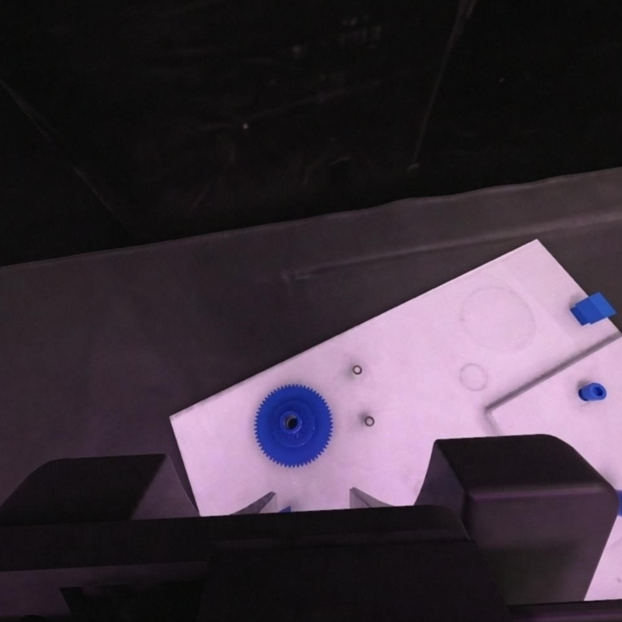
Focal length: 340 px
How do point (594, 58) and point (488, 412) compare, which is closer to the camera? Point (488, 412).
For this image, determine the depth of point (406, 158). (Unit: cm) 95.1 cm.
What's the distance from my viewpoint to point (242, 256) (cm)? 33.7 cm.
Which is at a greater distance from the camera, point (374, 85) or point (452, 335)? Point (374, 85).
